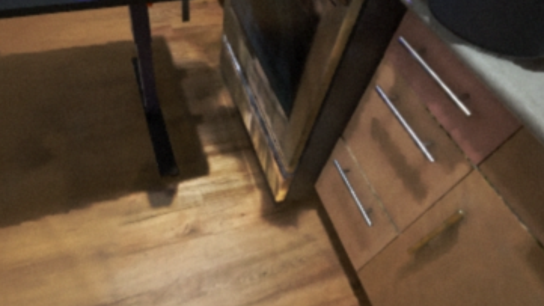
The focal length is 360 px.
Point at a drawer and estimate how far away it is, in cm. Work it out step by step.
Location: (388, 118)
Endpoints: (358, 103), (439, 199)
Size in pixels = √((439 − 358)² + (199 − 103)²) = 126 px
Actual size ≈ 29.4 cm
Distance from the camera = focal length × actual size ÷ size in pixels = 360 × 29.4 ÷ 126 = 84.0 cm
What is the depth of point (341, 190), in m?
1.06
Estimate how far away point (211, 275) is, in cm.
113.4
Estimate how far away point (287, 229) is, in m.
1.26
